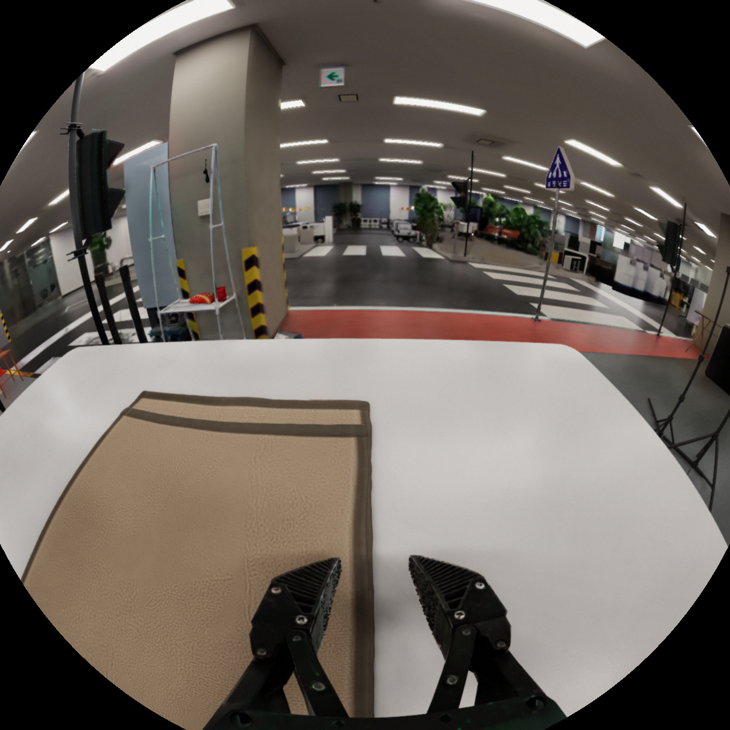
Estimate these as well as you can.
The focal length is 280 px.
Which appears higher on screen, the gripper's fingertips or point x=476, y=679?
The gripper's fingertips are higher in the picture.
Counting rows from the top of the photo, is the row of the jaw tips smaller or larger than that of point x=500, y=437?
The row number is larger for the jaw tips.
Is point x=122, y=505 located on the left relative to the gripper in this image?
yep
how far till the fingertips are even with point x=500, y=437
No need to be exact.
Roughly 4 in ahead of the tips.
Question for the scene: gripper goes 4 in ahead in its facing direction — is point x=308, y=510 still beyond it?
nope
